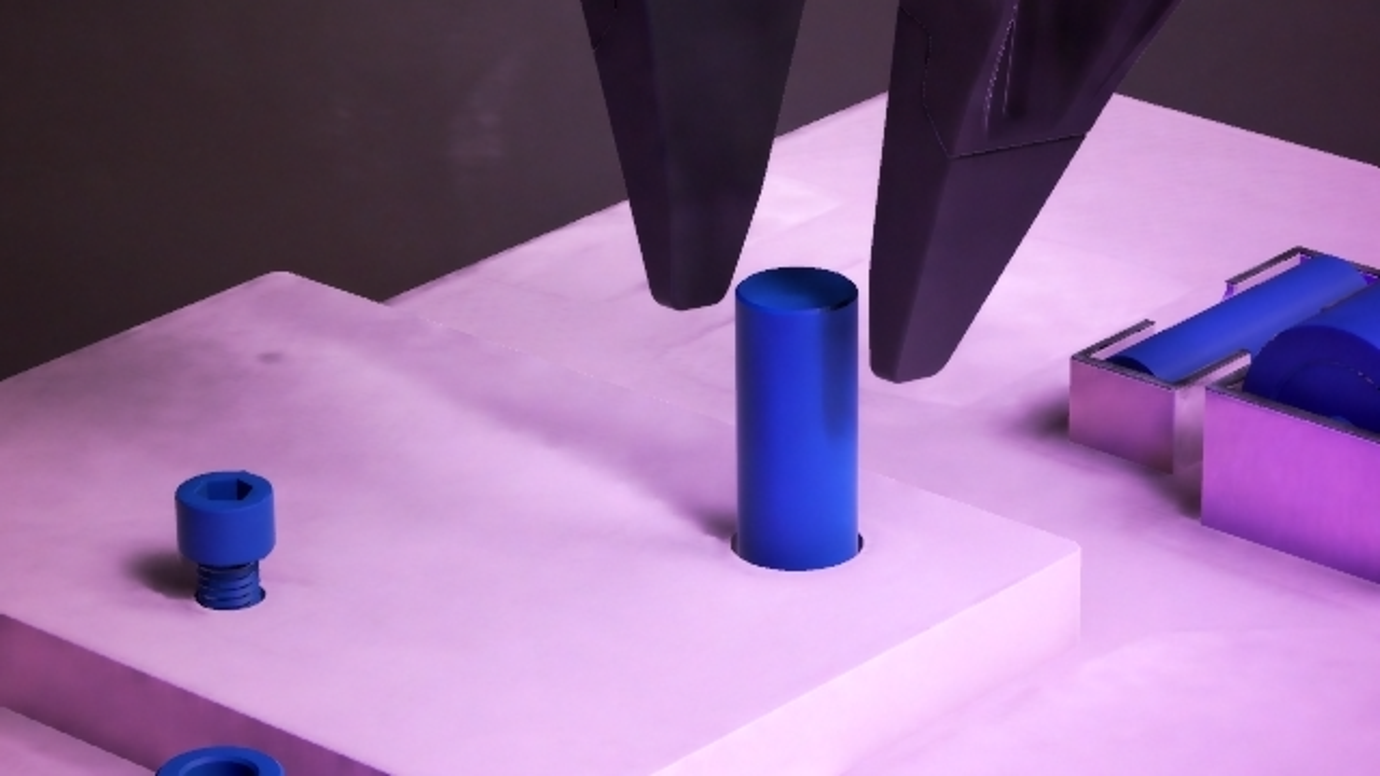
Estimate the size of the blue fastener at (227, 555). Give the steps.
True size: about 1.8 cm
Edges: (222, 472), (231, 609)
Size in pixels = sqrt((231 - 222)^2 + (609 - 472)^2) = 137 px
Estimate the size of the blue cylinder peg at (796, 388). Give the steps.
True size: about 3.9 cm
Edges: (796, 267), (796, 571)
Size in pixels = 571 - 267 = 304 px
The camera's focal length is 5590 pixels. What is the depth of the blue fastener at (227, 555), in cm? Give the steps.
Distance = focal length * true size / size in pixels = 5590 * 1.8 / 137 = 73.4 cm
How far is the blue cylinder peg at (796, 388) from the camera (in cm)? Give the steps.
Distance = focal length * true size / size in pixels = 5590 * 3.9 / 304 = 71.7 cm
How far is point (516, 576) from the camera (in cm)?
72.1
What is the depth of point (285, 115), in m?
0.937
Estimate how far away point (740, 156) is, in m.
0.727
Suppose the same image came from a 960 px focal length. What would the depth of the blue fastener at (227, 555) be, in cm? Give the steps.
Distance = focal length * true size / size in pixels = 960 * 1.8 / 137 = 12.6 cm
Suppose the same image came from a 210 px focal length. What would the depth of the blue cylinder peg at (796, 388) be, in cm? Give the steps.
Distance = focal length * true size / size in pixels = 210 * 3.9 / 304 = 2.7 cm
